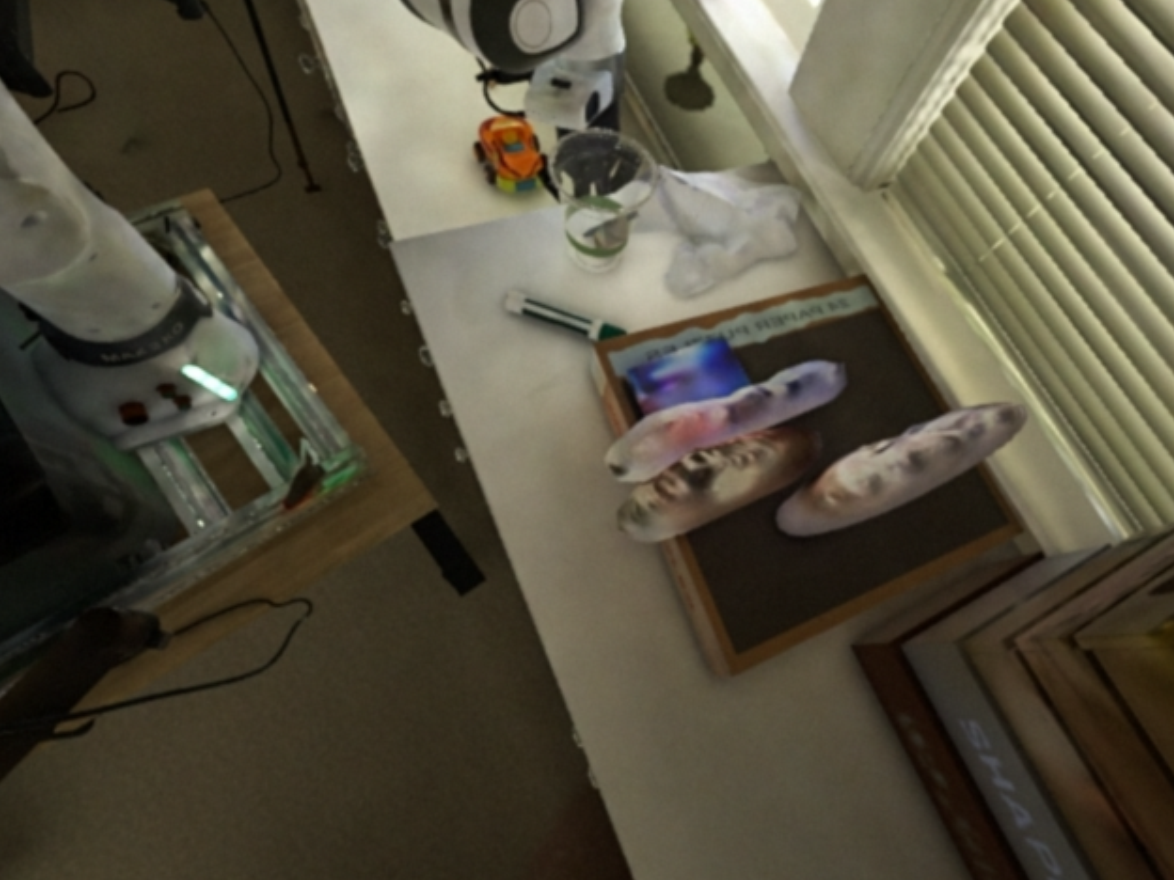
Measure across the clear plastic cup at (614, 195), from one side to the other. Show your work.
True size ≈ 8.5 cm
Edge pixels: (562, 208), (656, 185)
Size in the image = √((656 - 562)² + (208 - 185)²) = 97 px
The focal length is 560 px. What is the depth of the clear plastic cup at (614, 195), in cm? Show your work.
Distance from the camera = focal length · true size / size in the image = 560 · 8.5 / 97 = 49.1 cm
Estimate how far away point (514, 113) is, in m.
0.603
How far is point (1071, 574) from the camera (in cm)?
40.7
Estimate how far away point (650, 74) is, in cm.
90.1
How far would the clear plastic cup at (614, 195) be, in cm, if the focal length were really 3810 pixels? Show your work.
Distance from the camera = focal length · true size / size in the image = 3810 · 8.5 / 97 = 333.9 cm
